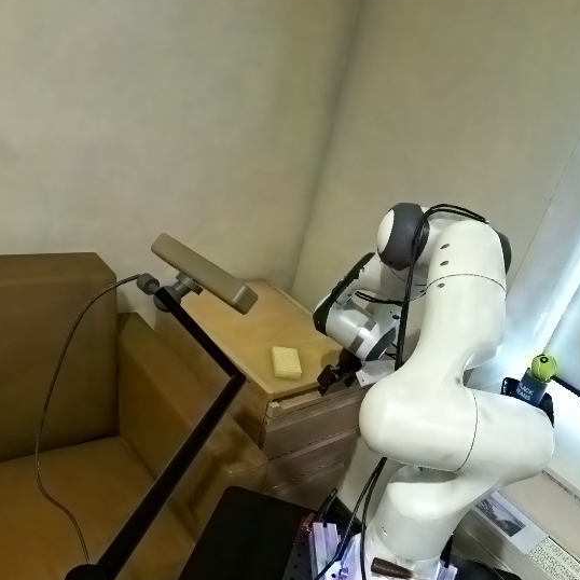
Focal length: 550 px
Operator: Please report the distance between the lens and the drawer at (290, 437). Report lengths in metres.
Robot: approx. 1.45 meters
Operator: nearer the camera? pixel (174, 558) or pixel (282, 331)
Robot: pixel (174, 558)
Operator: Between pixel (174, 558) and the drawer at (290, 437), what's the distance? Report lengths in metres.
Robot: approx. 0.42 meters
